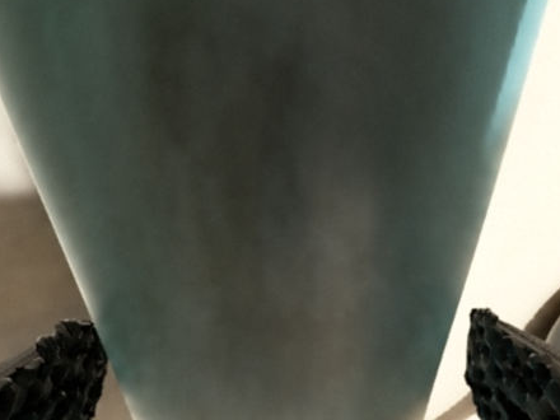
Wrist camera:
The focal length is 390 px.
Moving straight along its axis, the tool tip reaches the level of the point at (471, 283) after 8.7 cm.
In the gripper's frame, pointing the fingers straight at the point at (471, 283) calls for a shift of 9.7 cm to the right and 5.1 cm down.
